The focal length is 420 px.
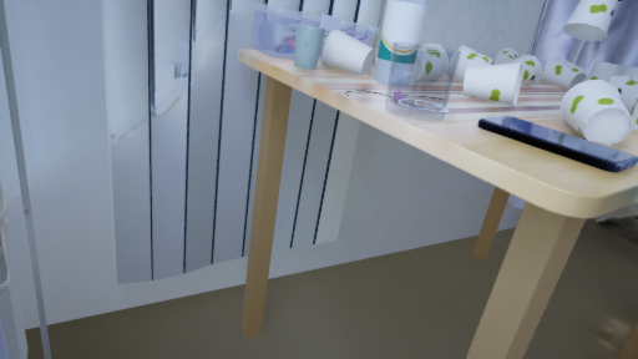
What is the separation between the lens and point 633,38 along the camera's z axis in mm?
1281

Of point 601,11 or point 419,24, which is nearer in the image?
point 419,24

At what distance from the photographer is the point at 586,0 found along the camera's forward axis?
74.0cm

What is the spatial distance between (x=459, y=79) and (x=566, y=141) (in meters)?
0.436

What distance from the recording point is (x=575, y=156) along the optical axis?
428mm

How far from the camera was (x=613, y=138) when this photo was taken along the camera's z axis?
1.728 ft

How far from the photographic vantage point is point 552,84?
1.121 metres

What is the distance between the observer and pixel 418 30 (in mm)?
655

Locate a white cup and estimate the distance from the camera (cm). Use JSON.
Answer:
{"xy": [357, 57], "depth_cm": 74.3}

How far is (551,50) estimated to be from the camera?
4.872ft

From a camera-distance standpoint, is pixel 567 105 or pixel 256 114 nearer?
pixel 567 105

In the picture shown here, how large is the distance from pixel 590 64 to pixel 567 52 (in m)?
0.084

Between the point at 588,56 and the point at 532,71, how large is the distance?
57.9 centimetres

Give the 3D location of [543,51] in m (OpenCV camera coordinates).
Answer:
(0.826, -0.469, 1.525)

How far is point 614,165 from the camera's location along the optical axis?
0.406m

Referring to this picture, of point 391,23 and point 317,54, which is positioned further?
point 317,54

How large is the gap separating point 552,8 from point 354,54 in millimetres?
1145

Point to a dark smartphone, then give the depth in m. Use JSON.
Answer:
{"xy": [515, 127], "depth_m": 0.484}

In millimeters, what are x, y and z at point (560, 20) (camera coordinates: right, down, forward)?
(838, -552, 1444)

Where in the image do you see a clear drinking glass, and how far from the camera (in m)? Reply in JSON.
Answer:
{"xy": [409, 75], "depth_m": 0.474}
